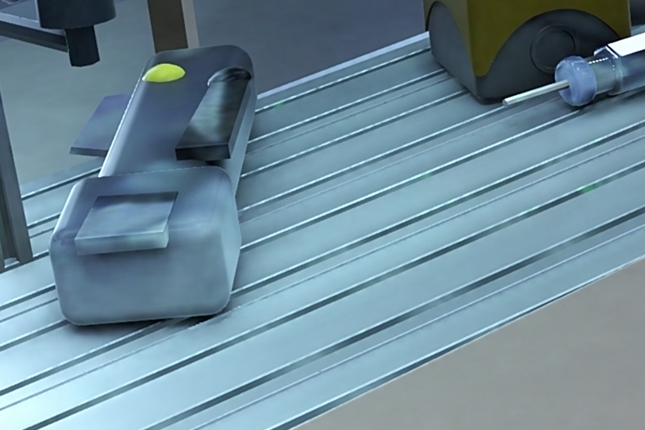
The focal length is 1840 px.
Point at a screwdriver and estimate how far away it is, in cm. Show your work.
Pixel: (633, 58)
Edges: (578, 56), (591, 99)
Apparent size = √((591 − 578)² + (99 − 56)²) = 45 px
True size ≈ 1.9 cm
Depth = focal length × true size ÷ apparent size = 1840 × 1.9 ÷ 45 = 77.7 cm
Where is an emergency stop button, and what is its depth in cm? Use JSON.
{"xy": [513, 29], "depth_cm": 79.2}
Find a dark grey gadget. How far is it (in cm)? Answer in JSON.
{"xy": [147, 183], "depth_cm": 67.4}
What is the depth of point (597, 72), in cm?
77.6
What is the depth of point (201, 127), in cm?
71.1
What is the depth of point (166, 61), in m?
0.810
